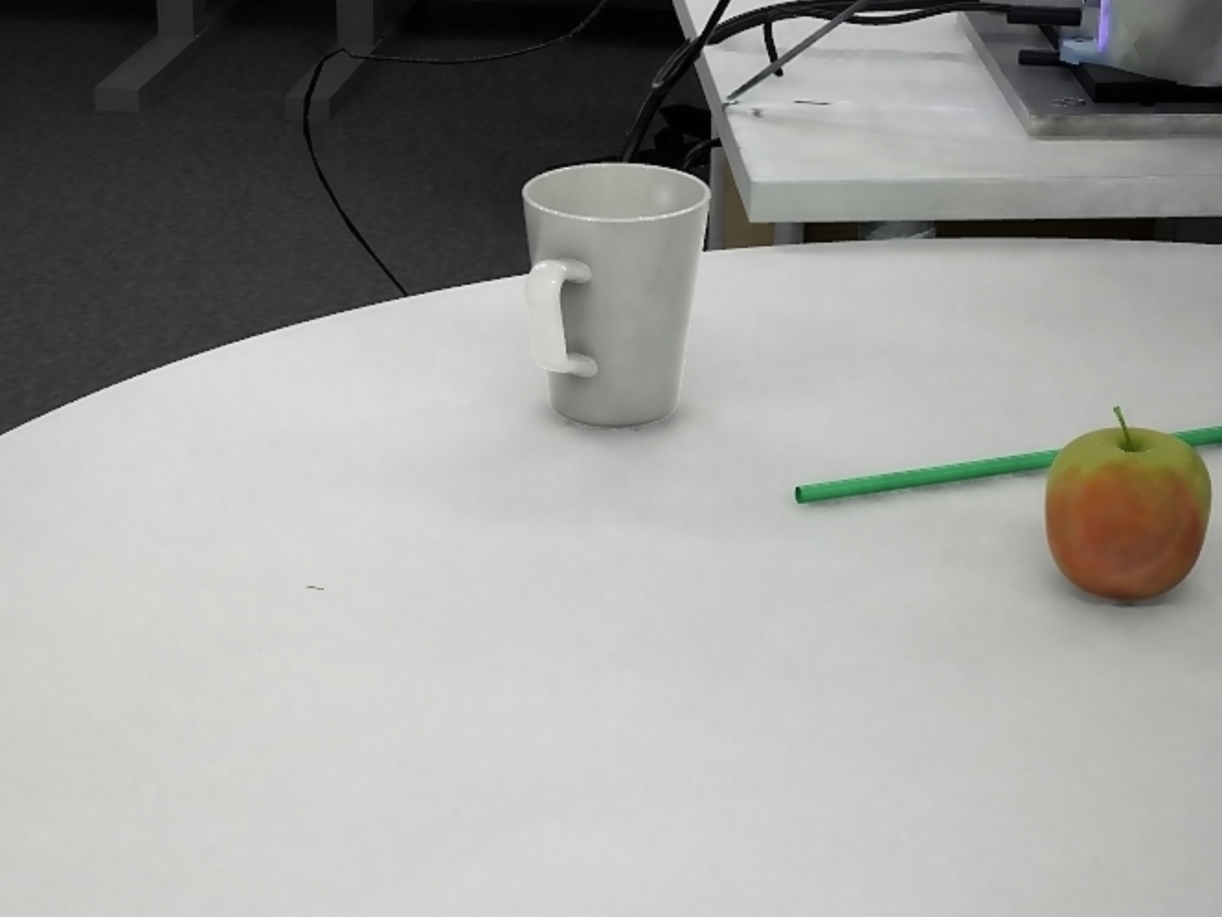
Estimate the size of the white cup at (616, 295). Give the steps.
Actual size ≈ 13.1 cm
Opposite edges: (616, 163), (616, 427)
Apparent size = 427 − 163 = 264 px
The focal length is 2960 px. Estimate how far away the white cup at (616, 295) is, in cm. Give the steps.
Distance from the camera = focal length × actual size / apparent size = 2960 × 13.1 / 264 = 146.9 cm
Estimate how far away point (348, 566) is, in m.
1.26
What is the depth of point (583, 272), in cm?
135.7
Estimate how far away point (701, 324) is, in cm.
153.6
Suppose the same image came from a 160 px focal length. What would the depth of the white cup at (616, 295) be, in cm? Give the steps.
Distance from the camera = focal length × actual size / apparent size = 160 × 13.1 / 264 = 7.9 cm
